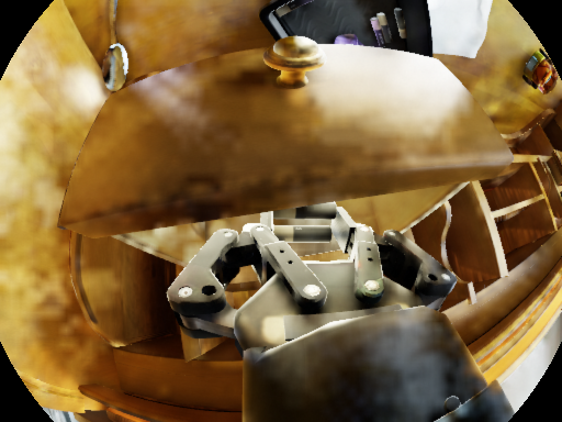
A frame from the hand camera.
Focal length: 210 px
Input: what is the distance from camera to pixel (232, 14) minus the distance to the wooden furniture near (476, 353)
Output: Just about 7.6 centimeters.
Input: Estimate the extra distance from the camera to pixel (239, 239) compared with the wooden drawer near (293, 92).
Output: Depth difference is 5.7 centimeters.
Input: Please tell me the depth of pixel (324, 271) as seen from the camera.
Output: 9.4 centimeters.
